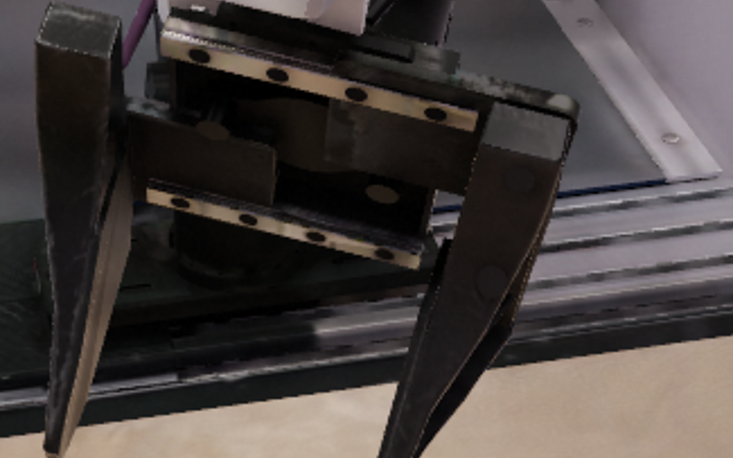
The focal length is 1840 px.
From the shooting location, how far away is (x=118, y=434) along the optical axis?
0.846 meters

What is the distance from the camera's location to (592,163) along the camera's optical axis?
103.9 cm

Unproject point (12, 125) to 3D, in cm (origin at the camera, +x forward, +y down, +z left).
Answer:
(105.6, -6.0, 20.4)

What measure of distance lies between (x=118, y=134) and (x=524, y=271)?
0.114 m

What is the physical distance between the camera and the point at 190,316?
35.95 inches

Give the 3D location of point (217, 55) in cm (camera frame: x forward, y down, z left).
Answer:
(45.5, -4.3, 3.7)

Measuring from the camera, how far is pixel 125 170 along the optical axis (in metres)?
0.492

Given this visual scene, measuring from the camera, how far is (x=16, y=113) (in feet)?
3.501

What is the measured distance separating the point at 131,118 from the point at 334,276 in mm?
415

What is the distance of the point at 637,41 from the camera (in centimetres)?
116.4

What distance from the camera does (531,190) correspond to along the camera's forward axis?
0.445 meters

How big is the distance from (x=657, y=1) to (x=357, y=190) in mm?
640

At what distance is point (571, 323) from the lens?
956mm

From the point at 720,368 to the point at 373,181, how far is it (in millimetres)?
450

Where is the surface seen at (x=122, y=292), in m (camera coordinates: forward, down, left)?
(0.894, 0.031, 0.119)

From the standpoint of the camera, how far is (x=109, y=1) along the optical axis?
3.891 feet
